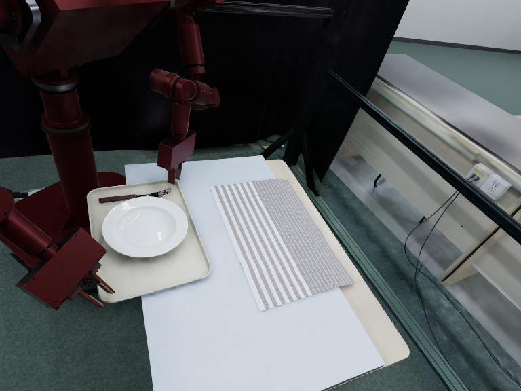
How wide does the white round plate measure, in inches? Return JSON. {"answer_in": 8.4}
